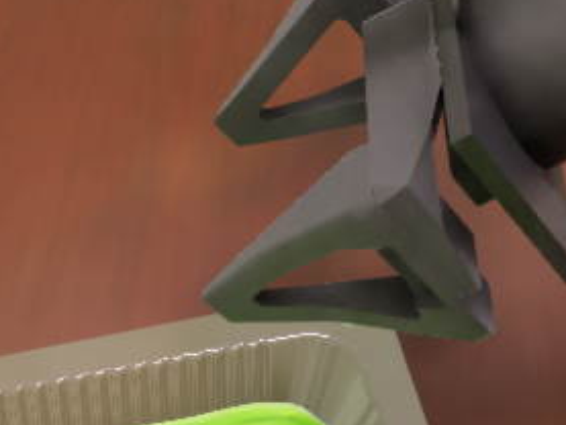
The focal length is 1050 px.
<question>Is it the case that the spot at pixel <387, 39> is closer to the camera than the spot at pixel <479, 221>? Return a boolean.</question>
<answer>true</answer>
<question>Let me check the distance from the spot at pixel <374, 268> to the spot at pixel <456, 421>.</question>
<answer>about 7.8cm</answer>
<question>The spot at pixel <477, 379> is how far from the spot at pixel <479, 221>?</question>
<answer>about 8.2cm</answer>
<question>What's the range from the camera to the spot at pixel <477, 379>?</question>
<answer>about 42.0cm</answer>
